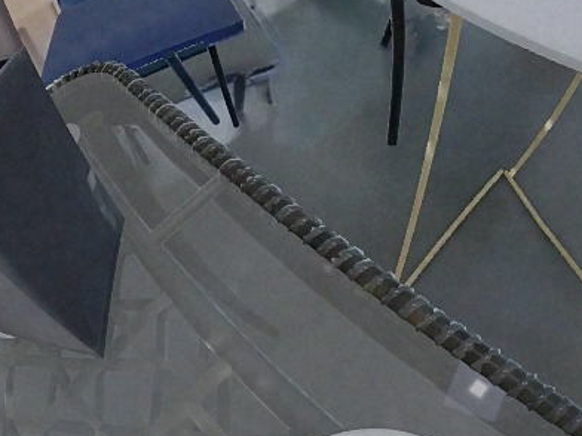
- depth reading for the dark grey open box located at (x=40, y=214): 0.14 m
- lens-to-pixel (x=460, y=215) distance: 0.91 m
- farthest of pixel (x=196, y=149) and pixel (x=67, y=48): pixel (x=67, y=48)
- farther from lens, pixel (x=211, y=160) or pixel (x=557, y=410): pixel (x=211, y=160)
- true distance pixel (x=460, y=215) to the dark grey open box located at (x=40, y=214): 0.89 m
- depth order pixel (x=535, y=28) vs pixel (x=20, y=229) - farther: pixel (x=535, y=28)
